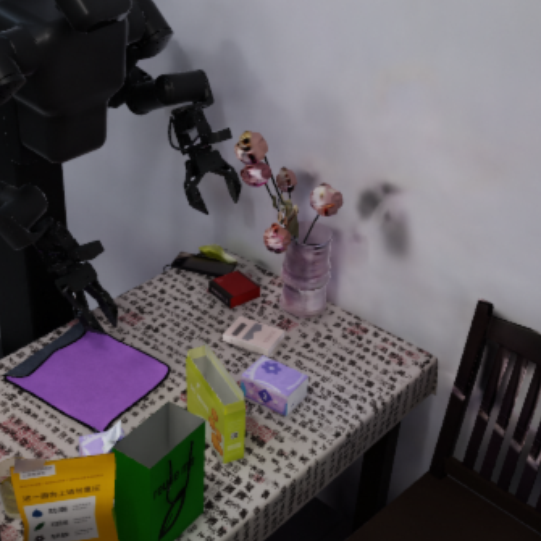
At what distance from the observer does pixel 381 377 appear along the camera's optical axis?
7.647 ft

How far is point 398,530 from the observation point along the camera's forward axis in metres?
2.303

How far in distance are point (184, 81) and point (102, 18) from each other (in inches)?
14.65

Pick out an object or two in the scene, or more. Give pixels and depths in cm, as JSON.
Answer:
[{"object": "purple tissue pack", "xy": [289, 383], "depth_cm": 219.7}, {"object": "yellow green snack box", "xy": [209, 373], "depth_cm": 214.5}, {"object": "green paper bag", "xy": [157, 457], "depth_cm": 187.4}, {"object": "black phone", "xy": [178, 262], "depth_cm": 269.2}, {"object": "yellow bag", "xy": [81, 512], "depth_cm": 164.6}]

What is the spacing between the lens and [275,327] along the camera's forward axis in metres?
2.480

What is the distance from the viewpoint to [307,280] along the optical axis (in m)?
2.444

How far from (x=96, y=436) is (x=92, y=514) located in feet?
1.238

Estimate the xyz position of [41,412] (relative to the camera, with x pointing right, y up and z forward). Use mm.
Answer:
(-514, -319, 2159)

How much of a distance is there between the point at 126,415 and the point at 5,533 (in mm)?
401

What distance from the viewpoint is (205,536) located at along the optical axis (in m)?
1.880

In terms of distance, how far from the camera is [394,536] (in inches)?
89.97

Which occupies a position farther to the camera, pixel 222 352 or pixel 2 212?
pixel 222 352

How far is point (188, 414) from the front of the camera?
1.813 meters

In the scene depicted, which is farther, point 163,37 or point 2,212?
point 163,37

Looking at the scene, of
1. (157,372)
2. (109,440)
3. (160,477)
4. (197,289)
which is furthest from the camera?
(197,289)

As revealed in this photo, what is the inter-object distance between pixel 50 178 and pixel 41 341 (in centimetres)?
45.1

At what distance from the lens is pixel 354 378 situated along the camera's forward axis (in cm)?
232.0

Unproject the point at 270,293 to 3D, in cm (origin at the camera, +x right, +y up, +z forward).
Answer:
(0.0, -6.2, 260.9)
